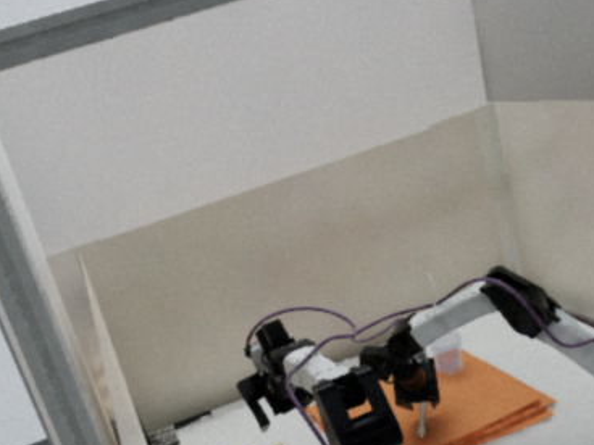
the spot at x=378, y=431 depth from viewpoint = 96 centimeters
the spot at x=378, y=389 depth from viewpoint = 98 centimeters
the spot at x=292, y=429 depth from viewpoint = 169 centimeters
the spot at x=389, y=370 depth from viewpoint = 146 centimeters
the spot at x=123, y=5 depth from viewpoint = 58 centimeters
